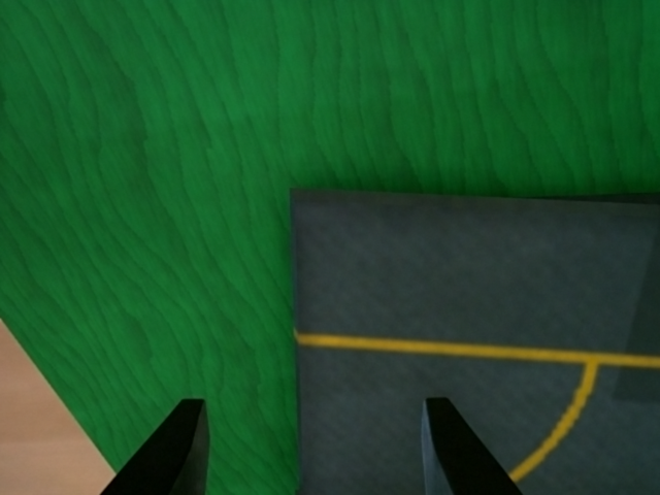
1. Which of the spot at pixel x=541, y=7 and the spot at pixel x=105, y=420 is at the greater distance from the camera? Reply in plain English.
It's the spot at pixel x=105, y=420.
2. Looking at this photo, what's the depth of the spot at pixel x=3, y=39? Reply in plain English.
121 mm.
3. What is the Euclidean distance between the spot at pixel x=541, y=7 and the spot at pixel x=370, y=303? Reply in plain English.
Just about 56 mm.
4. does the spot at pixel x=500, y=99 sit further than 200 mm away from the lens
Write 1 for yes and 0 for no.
0
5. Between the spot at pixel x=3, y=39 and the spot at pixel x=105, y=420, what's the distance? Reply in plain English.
My estimate is 97 mm.
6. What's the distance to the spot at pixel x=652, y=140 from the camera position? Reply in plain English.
It's about 121 mm away.
